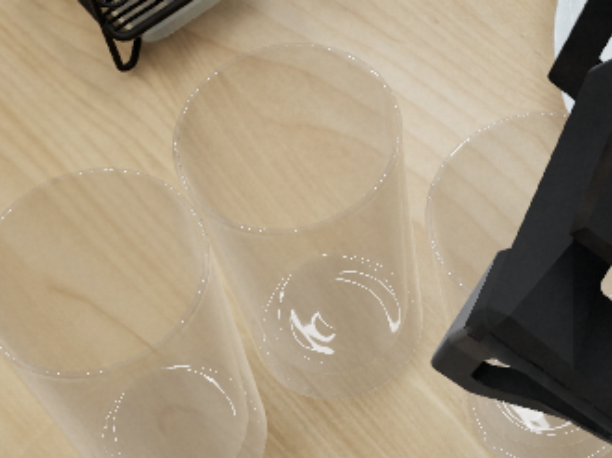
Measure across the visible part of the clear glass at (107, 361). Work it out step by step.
Real size ≈ 6.0 cm
Edges: (44, 411), (218, 275)
Size in pixels = √((218 − 44)² + (411 − 275)²) = 221 px
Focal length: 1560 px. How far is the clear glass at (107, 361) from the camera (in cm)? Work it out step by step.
Depth = focal length × real size ÷ size in pixels = 1560 × 6.0 ÷ 221 = 42.4 cm
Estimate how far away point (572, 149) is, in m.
0.330
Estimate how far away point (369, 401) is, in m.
0.497
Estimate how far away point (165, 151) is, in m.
0.551
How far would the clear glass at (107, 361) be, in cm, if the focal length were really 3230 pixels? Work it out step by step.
Depth = focal length × real size ÷ size in pixels = 3230 × 6.0 ÷ 221 = 87.7 cm
